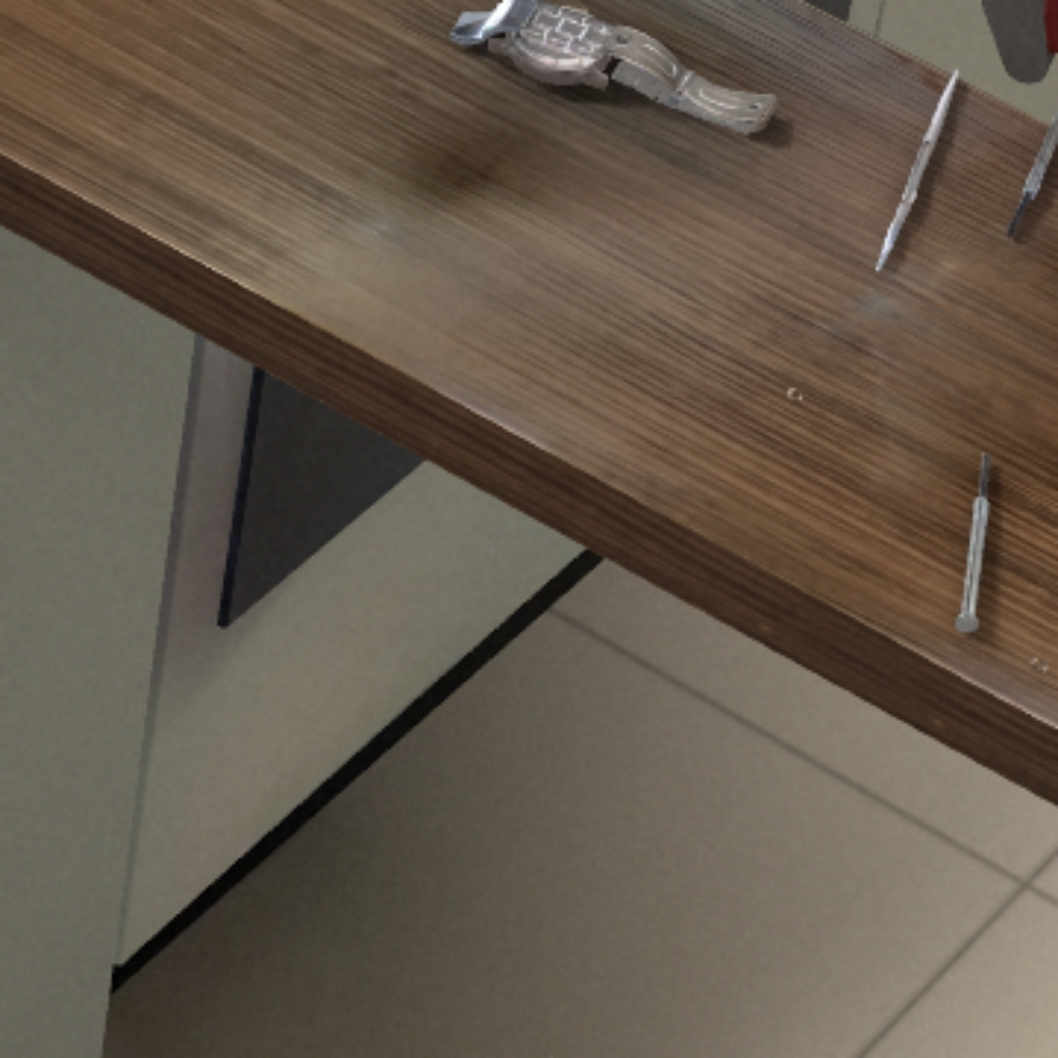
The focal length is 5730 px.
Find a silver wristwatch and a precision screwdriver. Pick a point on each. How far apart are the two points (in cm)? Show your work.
Silver wristwatch: at (545, 33), depth: about 234.0 cm
Precision screwdriver: at (971, 592), depth: about 213.6 cm
Offset in the image plane: about 27.6 cm
Depth offset = 234.0 - 213.6 = 20.4 cm
Total distance = sqrt(offset in the image plane^2 + depth offset^2) = sqrt(27.6^2 + 20.4^2) = 34.3 cm
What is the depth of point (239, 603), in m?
3.011
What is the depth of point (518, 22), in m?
2.340
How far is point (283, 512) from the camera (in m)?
3.002
